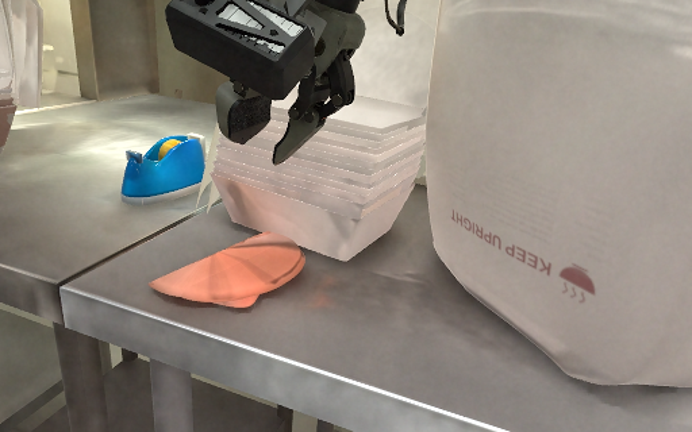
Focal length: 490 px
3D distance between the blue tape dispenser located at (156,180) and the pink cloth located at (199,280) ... 215 millimeters
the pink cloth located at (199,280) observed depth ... 399 millimeters
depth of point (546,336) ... 362 millimeters
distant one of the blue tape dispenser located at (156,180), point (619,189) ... the blue tape dispenser located at (156,180)
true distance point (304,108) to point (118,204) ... 332 millimeters
